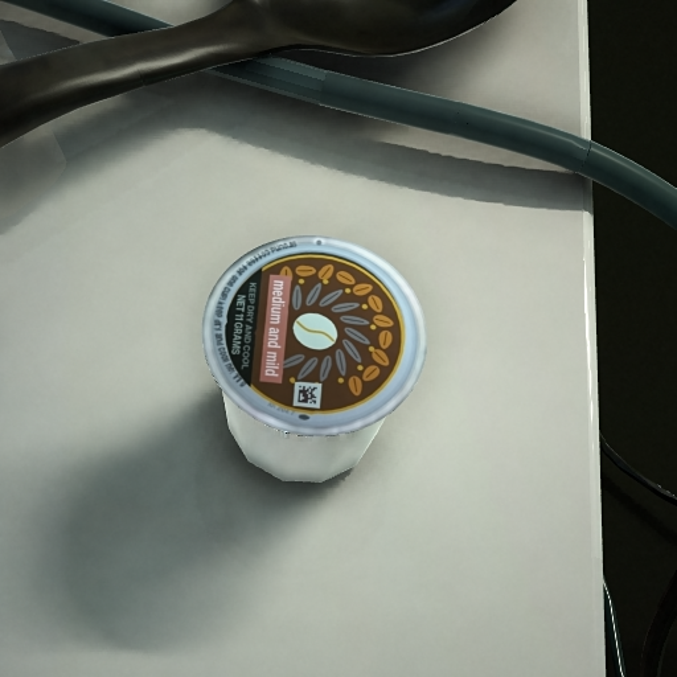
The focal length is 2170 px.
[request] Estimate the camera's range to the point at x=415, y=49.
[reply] 54.9 centimeters
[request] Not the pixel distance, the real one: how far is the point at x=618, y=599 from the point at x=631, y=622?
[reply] 1.7 centimeters
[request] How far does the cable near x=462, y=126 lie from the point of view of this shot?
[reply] 54.8 centimeters
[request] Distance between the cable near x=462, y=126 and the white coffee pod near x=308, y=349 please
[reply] 9.5 centimeters
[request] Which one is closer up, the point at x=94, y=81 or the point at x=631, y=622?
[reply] the point at x=94, y=81
